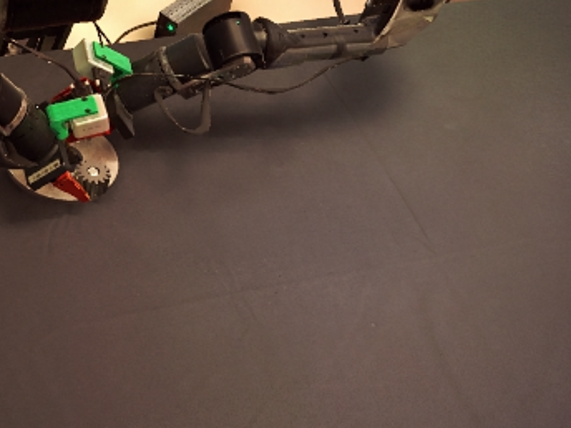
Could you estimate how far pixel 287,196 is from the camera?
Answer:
Roughly 7.1 feet from the viewpoint.
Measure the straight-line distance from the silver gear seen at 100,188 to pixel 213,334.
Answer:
0.8 feet or so.
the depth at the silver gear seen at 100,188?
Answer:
6.8 feet.
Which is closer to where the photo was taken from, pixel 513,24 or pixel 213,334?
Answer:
Pixel 213,334 is closer to the camera.
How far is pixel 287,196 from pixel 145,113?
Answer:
About 0.7 feet, straight-line.
